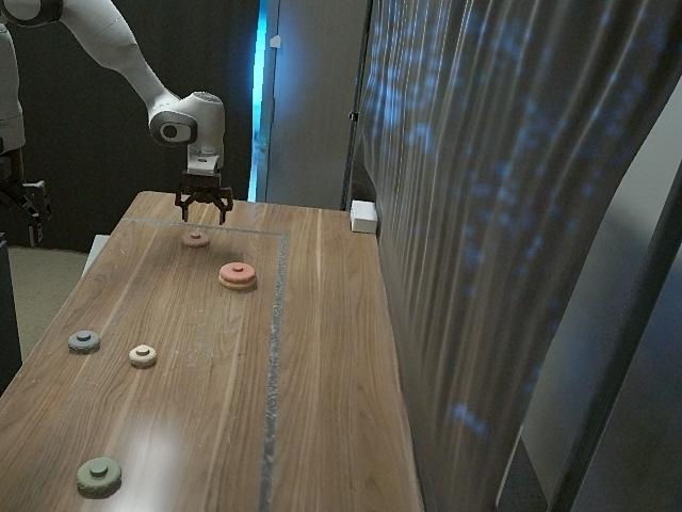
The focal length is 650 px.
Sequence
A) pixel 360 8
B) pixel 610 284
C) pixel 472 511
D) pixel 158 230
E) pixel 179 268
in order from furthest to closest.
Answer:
1. pixel 360 8
2. pixel 610 284
3. pixel 158 230
4. pixel 179 268
5. pixel 472 511

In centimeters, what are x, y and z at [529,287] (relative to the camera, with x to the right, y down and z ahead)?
(18.5, 3.1, 64.2)

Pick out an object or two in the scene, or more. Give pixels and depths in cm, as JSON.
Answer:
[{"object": "white box", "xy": [364, 222], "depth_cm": 193.5}]

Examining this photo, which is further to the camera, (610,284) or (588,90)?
(610,284)

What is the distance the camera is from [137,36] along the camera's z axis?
2.909 meters

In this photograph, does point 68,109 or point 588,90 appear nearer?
point 588,90

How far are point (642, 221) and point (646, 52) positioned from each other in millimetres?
1423

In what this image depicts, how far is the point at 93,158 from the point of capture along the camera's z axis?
3144 millimetres

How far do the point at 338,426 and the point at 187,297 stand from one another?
0.529 m

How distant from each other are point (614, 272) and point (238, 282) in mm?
1118

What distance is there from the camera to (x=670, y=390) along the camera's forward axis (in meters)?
1.607

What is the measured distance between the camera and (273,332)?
143.7 cm

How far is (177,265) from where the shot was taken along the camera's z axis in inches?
65.01

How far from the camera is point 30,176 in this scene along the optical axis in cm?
318.7

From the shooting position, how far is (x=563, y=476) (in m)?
0.597

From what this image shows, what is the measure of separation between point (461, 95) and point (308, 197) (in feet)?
7.899

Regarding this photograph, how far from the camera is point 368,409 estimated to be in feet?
4.088

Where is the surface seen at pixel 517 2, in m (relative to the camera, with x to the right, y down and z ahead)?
(0.213, -0.305, 0.787)
